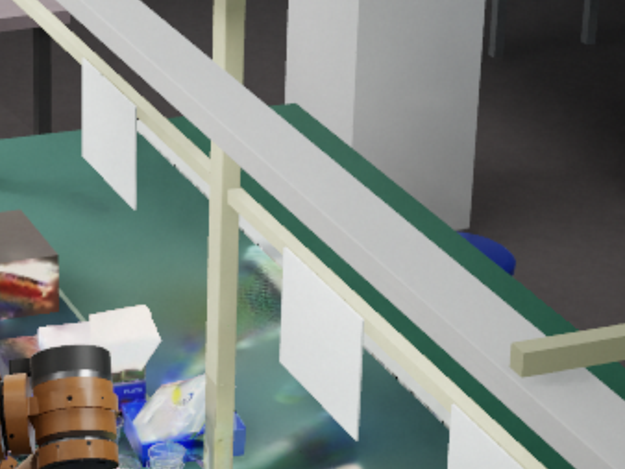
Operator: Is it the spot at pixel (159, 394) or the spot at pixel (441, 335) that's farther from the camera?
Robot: spot at pixel (159, 394)
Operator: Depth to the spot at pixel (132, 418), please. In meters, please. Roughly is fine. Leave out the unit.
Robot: 4.5
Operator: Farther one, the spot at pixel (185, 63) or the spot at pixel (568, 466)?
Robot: spot at pixel (568, 466)
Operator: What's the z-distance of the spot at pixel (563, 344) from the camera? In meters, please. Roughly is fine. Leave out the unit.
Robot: 2.6
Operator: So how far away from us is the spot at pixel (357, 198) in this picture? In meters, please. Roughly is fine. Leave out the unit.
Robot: 3.1
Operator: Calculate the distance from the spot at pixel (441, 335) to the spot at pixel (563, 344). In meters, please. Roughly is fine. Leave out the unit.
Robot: 0.2
